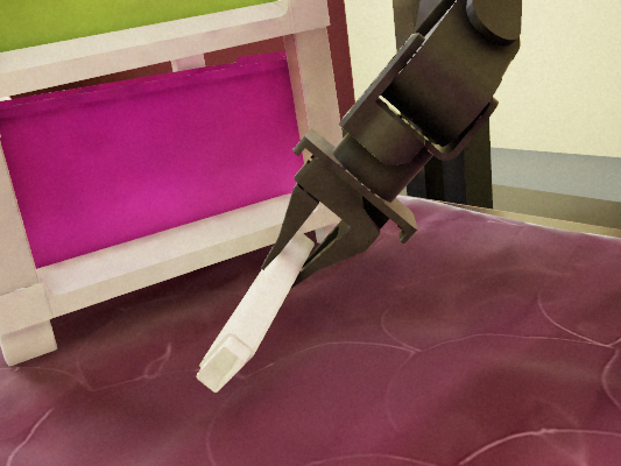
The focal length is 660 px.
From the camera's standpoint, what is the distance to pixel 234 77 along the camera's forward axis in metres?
0.59

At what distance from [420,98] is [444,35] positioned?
0.05 metres

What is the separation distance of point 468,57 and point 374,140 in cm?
8.4

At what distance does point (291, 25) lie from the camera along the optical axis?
581 millimetres

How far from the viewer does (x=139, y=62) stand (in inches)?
20.00

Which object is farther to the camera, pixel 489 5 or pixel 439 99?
pixel 489 5

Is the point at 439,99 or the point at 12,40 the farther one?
the point at 12,40

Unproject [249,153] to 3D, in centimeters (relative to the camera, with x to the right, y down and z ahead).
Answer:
(-5.7, -7.5, 61.7)

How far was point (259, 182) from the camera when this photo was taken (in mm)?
632

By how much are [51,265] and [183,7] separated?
0.24 m

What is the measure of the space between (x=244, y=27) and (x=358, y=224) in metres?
0.21

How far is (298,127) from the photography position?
0.62 meters

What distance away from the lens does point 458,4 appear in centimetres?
46.8

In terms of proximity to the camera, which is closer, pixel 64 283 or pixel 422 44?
pixel 422 44

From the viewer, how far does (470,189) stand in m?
1.22

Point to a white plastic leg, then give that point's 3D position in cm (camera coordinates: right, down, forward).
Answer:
(287, 263), at (-1.7, 2.2, 47.9)

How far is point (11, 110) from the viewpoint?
484 mm

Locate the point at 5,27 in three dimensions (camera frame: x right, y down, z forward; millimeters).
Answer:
(-228, -154, 486)
